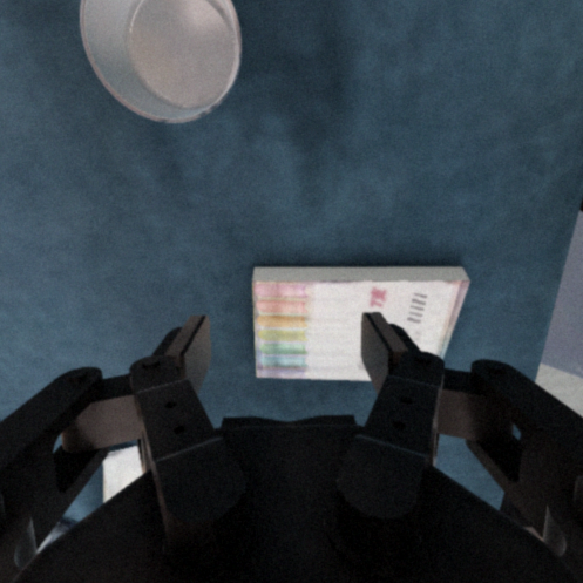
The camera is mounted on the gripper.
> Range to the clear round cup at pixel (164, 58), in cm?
16.1 centimeters
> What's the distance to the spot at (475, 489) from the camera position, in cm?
41.2 centimeters
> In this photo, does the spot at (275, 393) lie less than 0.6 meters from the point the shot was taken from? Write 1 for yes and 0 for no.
1
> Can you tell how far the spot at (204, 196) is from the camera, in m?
0.207 meters
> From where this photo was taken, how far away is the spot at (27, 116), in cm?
17.7 centimeters
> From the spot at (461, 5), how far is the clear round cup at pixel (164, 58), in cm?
14.2 centimeters
